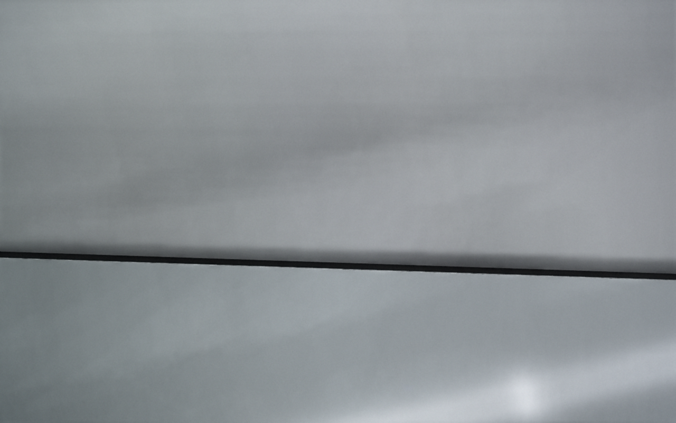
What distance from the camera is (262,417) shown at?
0.456ft

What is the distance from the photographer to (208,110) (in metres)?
0.13

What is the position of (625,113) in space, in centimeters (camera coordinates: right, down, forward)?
(5.6, -1.9, 13.4)

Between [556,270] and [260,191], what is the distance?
2.41 inches

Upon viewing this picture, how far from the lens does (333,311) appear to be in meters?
0.14

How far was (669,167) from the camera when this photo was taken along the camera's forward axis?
0.14 meters

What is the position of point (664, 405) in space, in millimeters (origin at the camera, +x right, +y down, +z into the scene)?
(65, 39, 139)

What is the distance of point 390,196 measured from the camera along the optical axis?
0.14 m

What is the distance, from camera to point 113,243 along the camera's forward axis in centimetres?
13.9

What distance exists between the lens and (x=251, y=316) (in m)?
0.14

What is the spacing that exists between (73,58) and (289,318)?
0.07 metres

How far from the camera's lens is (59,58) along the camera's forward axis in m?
0.13

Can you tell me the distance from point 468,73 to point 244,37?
1.71 inches

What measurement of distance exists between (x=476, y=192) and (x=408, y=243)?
0.02m

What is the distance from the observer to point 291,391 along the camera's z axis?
0.14m

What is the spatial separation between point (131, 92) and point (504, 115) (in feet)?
0.24

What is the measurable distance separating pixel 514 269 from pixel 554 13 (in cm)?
5.0

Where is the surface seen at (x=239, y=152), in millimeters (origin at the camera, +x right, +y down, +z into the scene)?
(-19, -12, 136)
